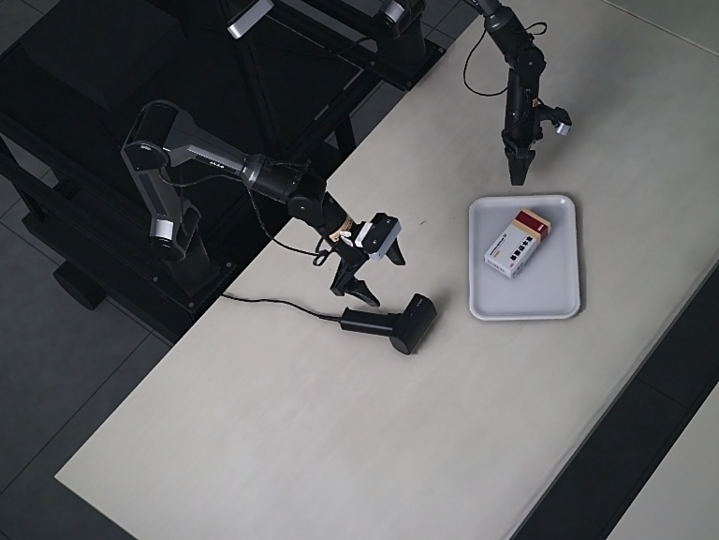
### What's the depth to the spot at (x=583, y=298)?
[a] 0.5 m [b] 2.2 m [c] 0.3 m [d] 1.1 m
[b]

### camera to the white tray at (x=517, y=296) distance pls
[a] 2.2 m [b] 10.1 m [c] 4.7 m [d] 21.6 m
[a]

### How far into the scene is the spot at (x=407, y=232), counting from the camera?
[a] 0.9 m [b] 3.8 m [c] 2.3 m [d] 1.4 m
[c]

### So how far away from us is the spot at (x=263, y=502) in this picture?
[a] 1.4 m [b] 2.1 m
[b]

